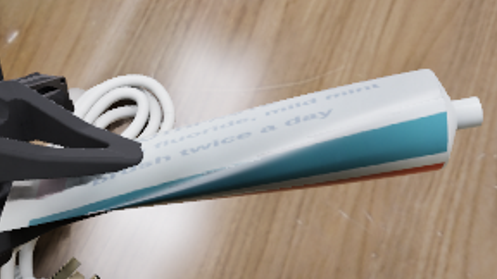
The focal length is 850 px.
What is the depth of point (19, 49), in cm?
50.5
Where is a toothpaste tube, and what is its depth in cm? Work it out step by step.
Position in the image: (397, 142)
Endpoints: (10, 189), (481, 111)
Size in pixels = √((481 − 10)² + (189 − 111)²) = 477 px
Physical size ≈ 17.2 cm
Depth = focal length × physical size ÷ size in pixels = 850 × 17.2 ÷ 477 = 30.6 cm
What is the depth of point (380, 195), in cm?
51.7
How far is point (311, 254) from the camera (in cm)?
49.4
